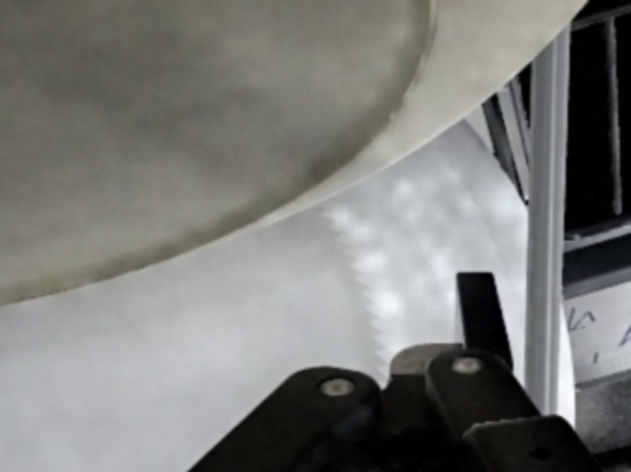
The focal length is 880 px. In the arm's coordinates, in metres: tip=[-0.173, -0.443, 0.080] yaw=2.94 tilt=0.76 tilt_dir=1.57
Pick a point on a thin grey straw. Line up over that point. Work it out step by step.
Thin grey straw: pixel (547, 314)
Going straight down, the gripper lands at: (546, 161)
Error right in the image ≈ -0.004 m
Error up in the image ≈ -0.019 m
Image right, in the arm's axes = (cos(yaw), sin(yaw)) = (cos(2.94), sin(2.94)) = (-0.980, 0.200)
Image up, in the arm's axes = (-sin(yaw), cos(yaw)) = (-0.200, -0.980)
Move = error right × image right + error up × image up = -0.004 × (-0.980, 0.200) + (-0.019) × (-0.200, -0.980) = (0.008, 0.018) m
New position = tip + move = (-0.173, -0.443) + (0.008, 0.018) = (-0.165, -0.425) m
Distance to move = √(0.008² + 0.018²) = 0.01970 m
Lined up before the move (within 0.02 m)? 0.01970 < 0.02, so yes
